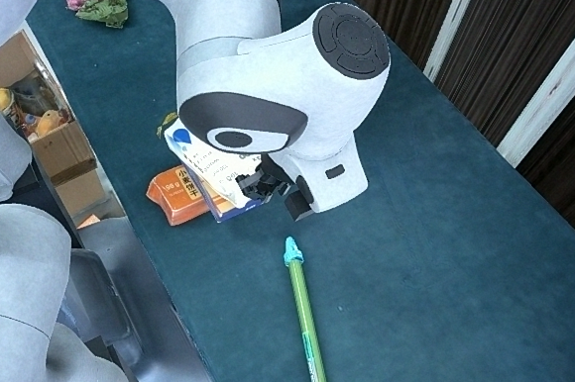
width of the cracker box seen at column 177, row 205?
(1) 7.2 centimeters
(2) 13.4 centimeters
(1) 7.2 centimeters
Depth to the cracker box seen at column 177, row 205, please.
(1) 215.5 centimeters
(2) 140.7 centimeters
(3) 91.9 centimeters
(3) 91.9 centimeters
